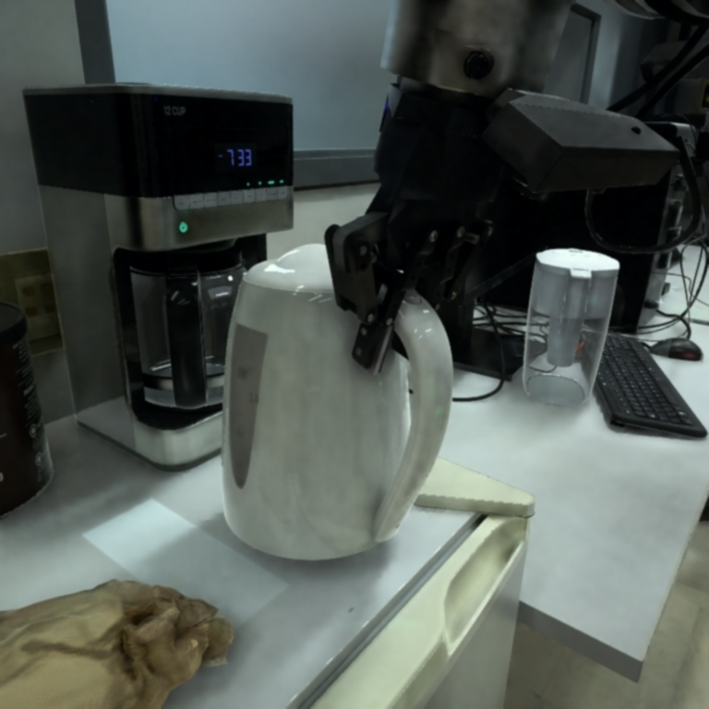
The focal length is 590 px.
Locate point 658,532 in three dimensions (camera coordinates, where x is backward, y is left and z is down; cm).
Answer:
(-73.5, -38.1, 22.3)

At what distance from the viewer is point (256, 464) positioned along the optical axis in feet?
1.379

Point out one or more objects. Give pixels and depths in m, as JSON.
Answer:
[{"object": "white electric kettle", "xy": [327, 486], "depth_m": 0.414}, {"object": "coffee maker", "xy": [221, 162], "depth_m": 0.542}, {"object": "black keyboard", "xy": [644, 406], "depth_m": 1.015}, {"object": "black computer mouse", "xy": [671, 348], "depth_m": 1.303}, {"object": "water filter pitcher", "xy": [561, 340], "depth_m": 1.007}]

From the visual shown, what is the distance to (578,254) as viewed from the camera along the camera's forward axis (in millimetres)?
1036

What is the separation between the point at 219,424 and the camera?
2.028ft

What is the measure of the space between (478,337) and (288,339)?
103.3 centimetres

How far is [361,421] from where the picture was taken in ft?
1.346

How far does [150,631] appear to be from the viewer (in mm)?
341

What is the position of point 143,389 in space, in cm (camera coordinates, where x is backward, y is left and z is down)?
(-60.4, 21.7, 3.6)

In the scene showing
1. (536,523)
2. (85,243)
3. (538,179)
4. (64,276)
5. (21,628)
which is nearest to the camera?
(538,179)

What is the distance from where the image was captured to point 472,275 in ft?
3.342

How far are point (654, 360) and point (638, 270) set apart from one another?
0.239 metres

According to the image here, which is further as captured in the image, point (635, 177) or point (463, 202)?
point (463, 202)

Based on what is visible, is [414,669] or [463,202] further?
[414,669]

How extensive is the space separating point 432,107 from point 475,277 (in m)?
0.762

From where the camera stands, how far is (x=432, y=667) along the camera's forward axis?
0.401 metres

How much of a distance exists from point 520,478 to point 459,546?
1.167ft

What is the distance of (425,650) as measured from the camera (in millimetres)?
402
